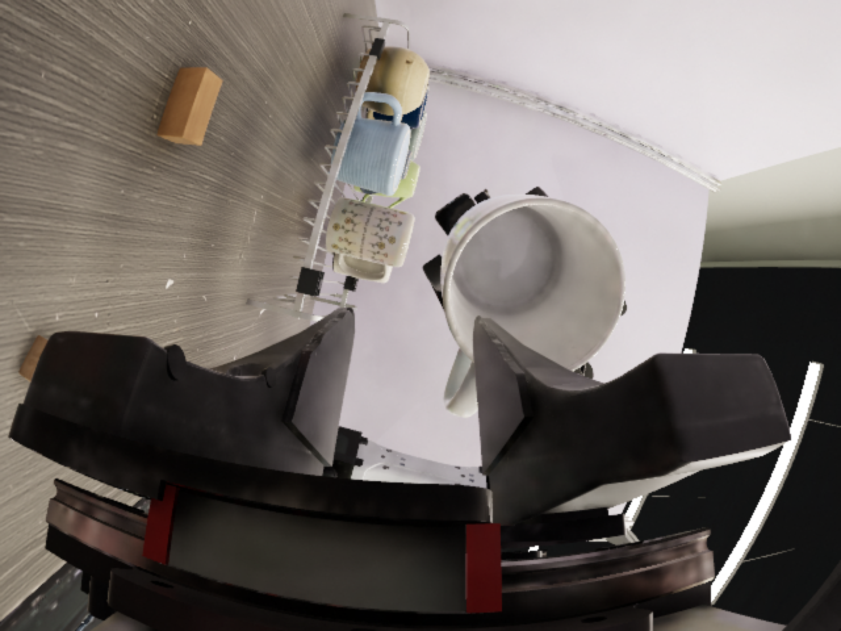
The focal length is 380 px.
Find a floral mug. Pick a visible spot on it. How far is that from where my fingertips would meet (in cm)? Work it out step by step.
Where the fingertips would meet: pixel (413, 308), depth ≈ 14.4 cm
Floral mug: pixel (351, 238), depth ≈ 54.0 cm
Ahead = object depth − fingertip depth = 54.0 − 14.4 = 39.6 cm
Right of the fingertips ≈ -9.7 cm
Down from the fingertips ≈ -10.9 cm
Distance = √(ahead² + right² + down²) = √(39.6² + (-9.7)² + (-10.9)²) = 42.2 cm
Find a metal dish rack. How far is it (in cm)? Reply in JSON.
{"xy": [309, 288], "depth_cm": 42.4}
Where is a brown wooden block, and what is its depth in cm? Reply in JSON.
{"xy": [185, 92], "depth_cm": 18.5}
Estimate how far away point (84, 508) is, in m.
0.029
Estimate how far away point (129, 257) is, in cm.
20.1
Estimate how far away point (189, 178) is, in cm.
24.6
